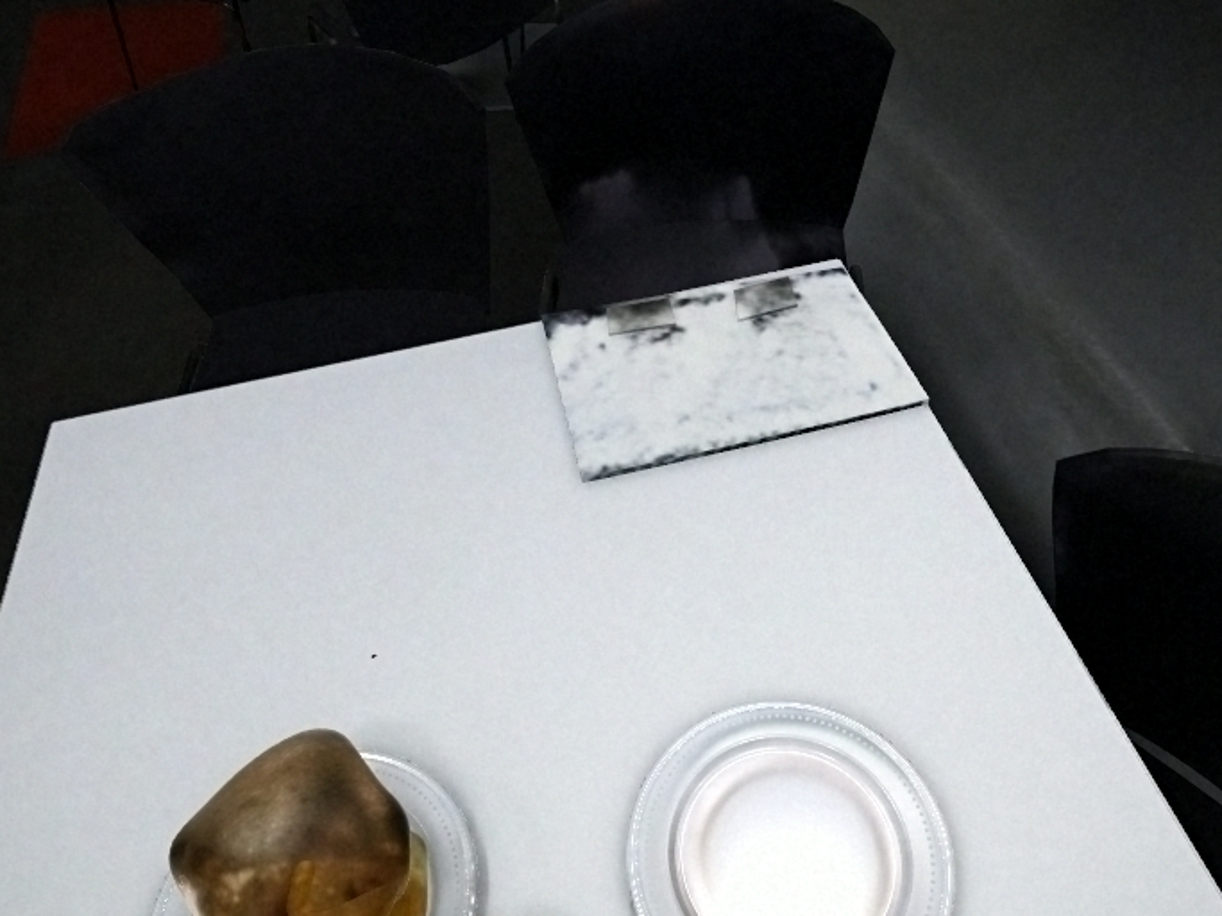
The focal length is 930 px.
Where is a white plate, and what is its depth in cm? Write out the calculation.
Position in the image: (784, 856)
Edges: (626, 843), (951, 843)
Apparent size = 951 − 626 = 325 px
Actual size ≈ 19.1 cm
Depth = focal length × actual size / apparent size = 930 × 19.1 / 325 = 54.7 cm
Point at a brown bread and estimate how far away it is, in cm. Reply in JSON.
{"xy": [249, 857], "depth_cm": 46.8}
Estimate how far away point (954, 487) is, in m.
0.726
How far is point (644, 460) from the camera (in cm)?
74.9
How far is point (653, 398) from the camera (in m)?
0.794
